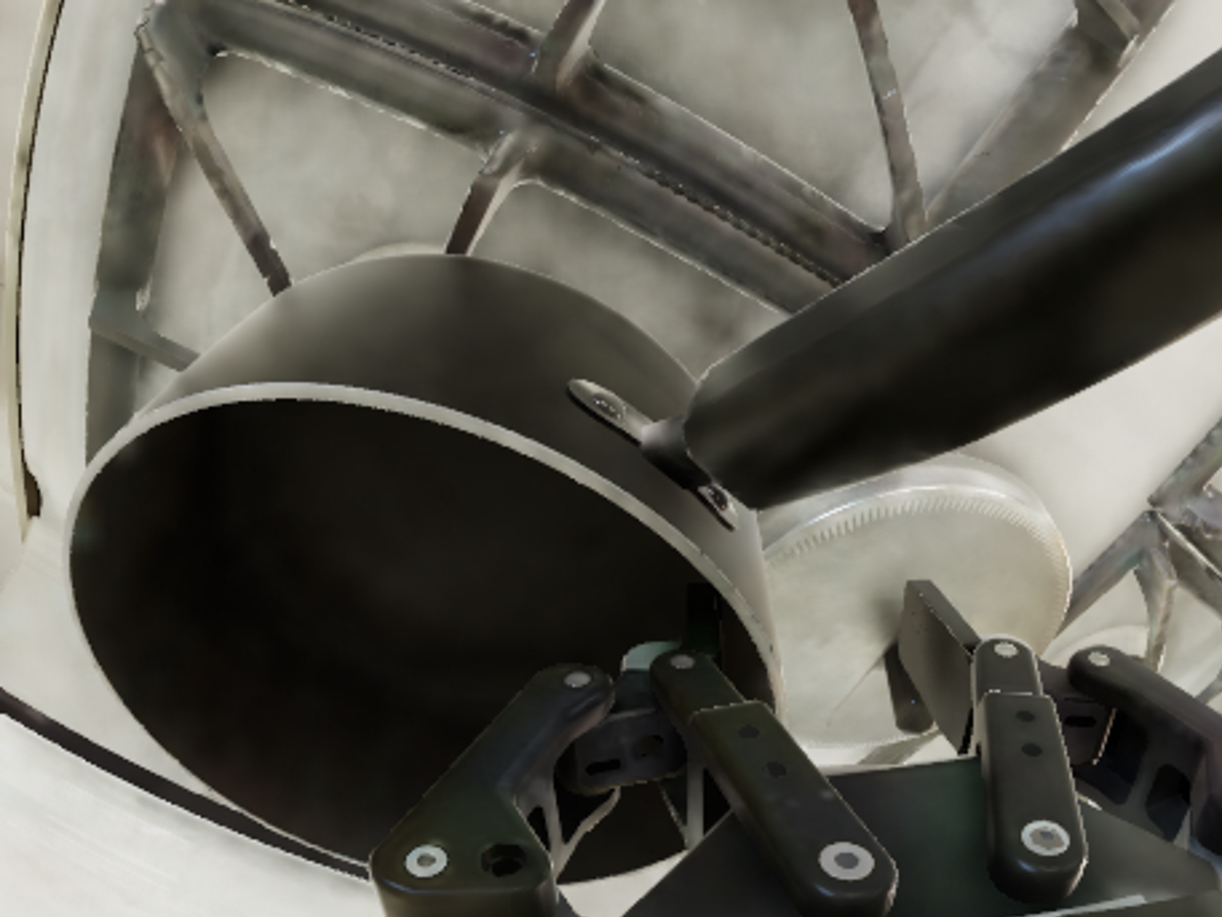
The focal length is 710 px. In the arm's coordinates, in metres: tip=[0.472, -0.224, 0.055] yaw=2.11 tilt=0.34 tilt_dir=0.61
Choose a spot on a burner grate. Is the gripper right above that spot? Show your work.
Burner grate: at (1201, 509)
Spot straight below the gripper: (769, 446)
Gap right in the picture ≈ 0.186 m
Gap up in the picture ≈ -0.020 m
Picture right, in the arm's axes = (cos(yaw), sin(yaw)) = (cos(2.11), sin(2.11)) = (-0.513, 0.858)
Picture up, in the arm's axes = (-sin(yaw), cos(yaw)) = (-0.858, -0.513)
Move = gap right · picture right + gap up · picture up = 0.186 · (-0.513, 0.858) + (-0.020) · (-0.858, -0.513) = (-0.078, 0.170) m
Goal = tip + move = (0.472, -0.224) + (-0.078, 0.170) = (0.394, -0.054) m
Distance to move = √((-0.078)² + 0.170²) = 0.187 m
Lined up (within 0.02 m)? 0.187 ≥ 0.02, so no
